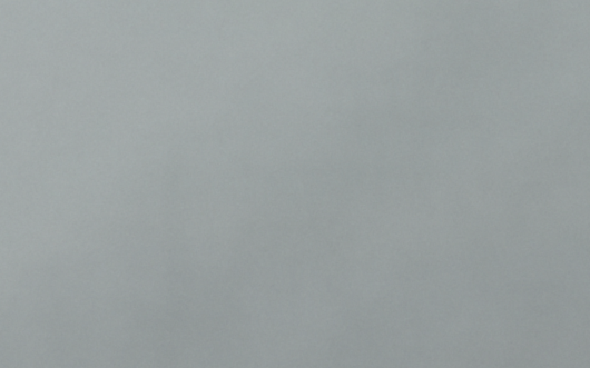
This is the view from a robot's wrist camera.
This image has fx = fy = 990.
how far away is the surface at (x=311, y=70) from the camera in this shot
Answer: 0.242 m
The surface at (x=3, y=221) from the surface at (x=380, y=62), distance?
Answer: 0.098 m
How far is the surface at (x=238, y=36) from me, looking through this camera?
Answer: 0.238 m
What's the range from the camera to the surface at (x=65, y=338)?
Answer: 0.238 m
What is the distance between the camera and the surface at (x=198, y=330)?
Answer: 0.244 m
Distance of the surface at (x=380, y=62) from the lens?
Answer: 0.245 m
